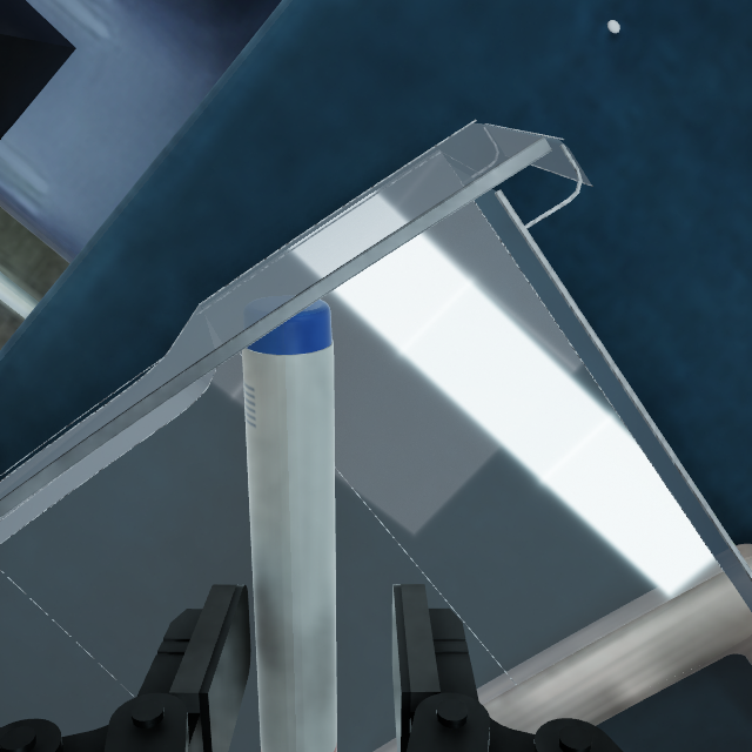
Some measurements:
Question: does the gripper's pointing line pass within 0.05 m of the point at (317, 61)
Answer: Nope

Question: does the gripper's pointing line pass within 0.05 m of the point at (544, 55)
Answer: Nope

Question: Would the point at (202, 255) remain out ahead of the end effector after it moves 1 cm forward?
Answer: Yep

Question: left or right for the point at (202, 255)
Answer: Left

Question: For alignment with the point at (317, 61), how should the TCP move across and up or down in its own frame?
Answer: Right by 0.001 m and up by 0.114 m

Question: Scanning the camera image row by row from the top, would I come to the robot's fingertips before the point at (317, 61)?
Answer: Nope

